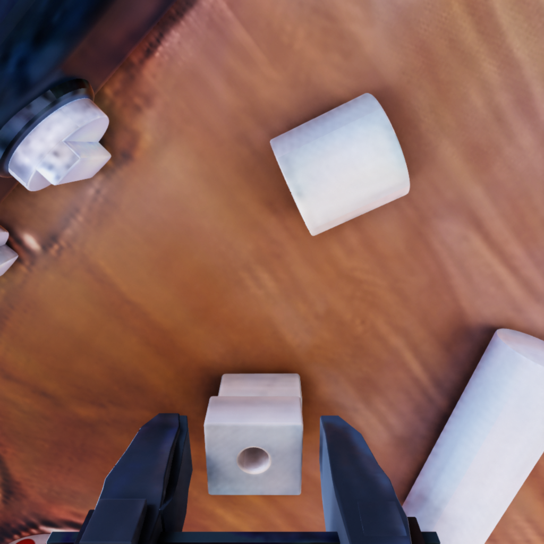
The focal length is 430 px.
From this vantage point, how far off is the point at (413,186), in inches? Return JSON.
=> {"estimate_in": 5.5}
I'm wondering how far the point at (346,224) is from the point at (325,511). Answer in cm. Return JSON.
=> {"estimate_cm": 9.0}
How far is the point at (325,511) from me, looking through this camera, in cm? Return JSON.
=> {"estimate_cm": 13.3}
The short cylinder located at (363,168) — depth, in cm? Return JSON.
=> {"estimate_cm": 10.9}
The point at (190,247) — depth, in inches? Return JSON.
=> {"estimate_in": 5.8}
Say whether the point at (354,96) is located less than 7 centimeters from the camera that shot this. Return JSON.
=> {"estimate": false}
